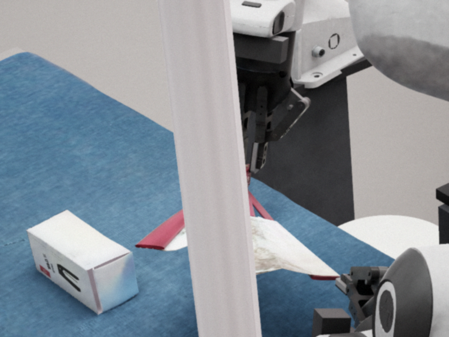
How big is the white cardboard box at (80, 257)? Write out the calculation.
Real size: about 14.5 cm
Endpoints: (35, 225), (133, 296)
Size in pixels = sqrt((133 - 35)^2 + (296 - 225)^2) = 121 px
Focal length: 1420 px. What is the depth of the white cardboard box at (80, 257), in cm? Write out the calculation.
Depth = focal length * real size / size in pixels = 1420 * 14.5 / 121 = 170.2 cm
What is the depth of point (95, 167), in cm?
186.8
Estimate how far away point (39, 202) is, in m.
1.81
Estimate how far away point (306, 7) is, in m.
1.97
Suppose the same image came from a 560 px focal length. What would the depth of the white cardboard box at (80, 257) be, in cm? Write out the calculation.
Depth = focal length * real size / size in pixels = 560 * 14.5 / 121 = 67.1 cm
